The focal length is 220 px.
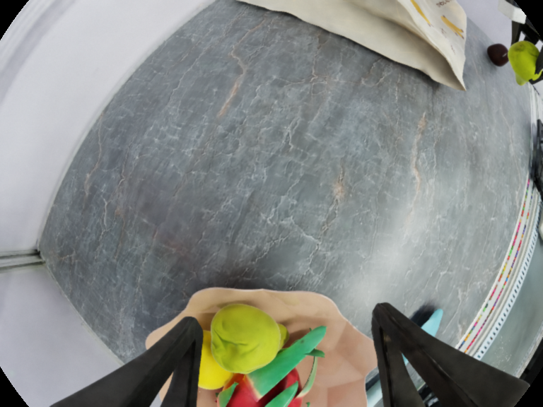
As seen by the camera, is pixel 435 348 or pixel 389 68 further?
pixel 389 68

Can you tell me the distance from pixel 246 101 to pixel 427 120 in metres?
0.254

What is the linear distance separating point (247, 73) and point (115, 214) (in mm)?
262

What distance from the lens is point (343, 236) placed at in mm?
235

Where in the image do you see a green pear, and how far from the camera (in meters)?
(248, 328), 0.153 meters

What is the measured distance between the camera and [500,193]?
229 millimetres

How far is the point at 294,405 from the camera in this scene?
0.150 metres

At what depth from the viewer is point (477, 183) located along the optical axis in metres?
0.232

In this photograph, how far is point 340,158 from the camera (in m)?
0.241

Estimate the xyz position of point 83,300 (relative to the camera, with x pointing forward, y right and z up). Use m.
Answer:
(0.240, -0.311, -0.161)

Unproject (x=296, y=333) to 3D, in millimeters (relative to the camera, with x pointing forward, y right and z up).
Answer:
(213, 28, -146)

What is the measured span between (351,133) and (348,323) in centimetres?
21.1

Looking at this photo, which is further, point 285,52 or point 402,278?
point 285,52

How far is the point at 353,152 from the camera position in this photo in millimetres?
241

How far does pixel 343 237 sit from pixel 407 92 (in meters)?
0.231

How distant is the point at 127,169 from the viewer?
25.0 centimetres

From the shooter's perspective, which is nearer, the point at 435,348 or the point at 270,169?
the point at 435,348

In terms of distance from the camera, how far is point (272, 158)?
0.799ft
